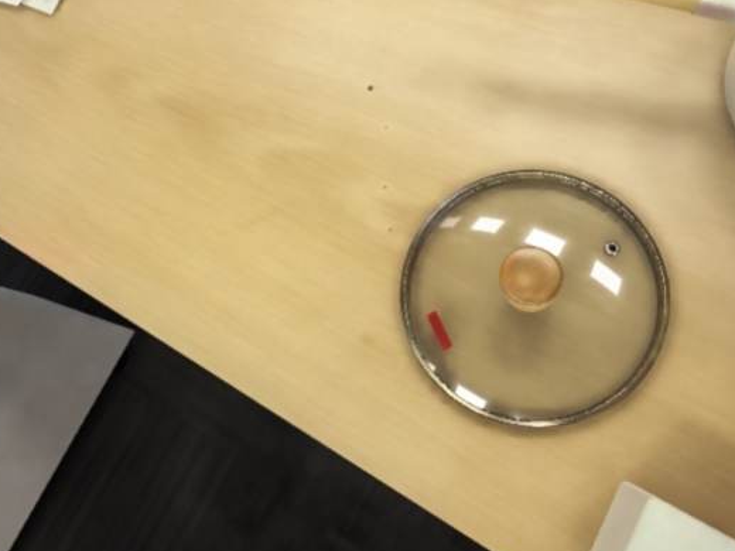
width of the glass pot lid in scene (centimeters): 16.5
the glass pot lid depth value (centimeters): 34.9
